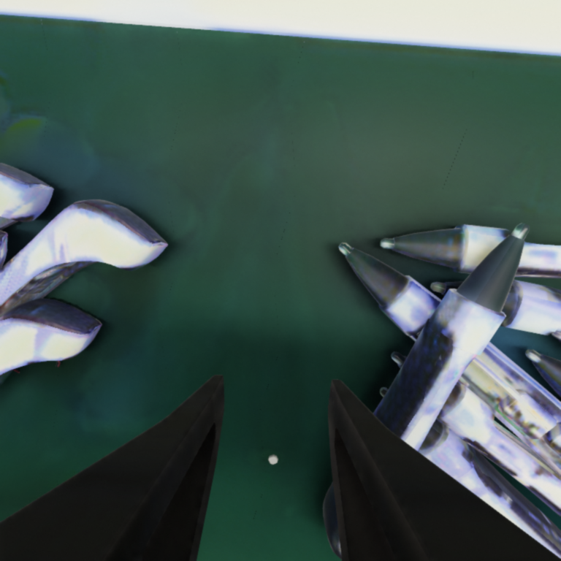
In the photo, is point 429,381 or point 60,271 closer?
point 429,381

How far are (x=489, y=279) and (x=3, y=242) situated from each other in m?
0.203

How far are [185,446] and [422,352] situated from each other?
4.18 inches

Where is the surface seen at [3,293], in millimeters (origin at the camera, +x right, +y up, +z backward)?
(-127, -6, -159)

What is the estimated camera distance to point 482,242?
0.467 feet

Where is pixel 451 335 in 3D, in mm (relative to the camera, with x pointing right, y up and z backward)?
(66, -21, -134)

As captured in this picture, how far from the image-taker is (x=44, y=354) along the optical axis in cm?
16.6

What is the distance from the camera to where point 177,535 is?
85mm

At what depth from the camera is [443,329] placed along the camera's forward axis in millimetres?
137

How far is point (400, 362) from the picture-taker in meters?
0.164

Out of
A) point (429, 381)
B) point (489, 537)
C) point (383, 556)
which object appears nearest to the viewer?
point (489, 537)

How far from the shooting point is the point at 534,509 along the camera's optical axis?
0.170 metres

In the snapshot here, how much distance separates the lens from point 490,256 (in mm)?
133

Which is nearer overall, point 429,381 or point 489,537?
point 489,537

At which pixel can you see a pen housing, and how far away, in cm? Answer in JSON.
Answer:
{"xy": [431, 380], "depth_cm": 13.8}

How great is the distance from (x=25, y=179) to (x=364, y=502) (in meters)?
0.179

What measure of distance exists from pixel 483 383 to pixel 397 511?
139 millimetres

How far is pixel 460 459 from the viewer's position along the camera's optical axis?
0.527 ft
